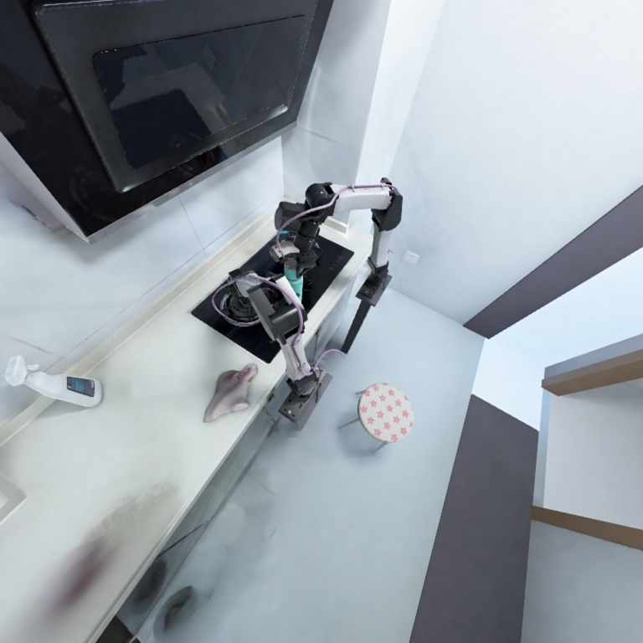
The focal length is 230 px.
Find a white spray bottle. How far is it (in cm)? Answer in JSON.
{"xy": [49, 383], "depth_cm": 62.4}
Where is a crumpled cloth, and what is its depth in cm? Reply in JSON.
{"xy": [234, 382], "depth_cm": 83.0}
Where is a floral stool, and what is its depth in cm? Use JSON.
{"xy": [381, 403], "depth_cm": 120.0}
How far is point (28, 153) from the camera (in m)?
0.366
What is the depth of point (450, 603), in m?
1.165
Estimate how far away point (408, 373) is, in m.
1.756
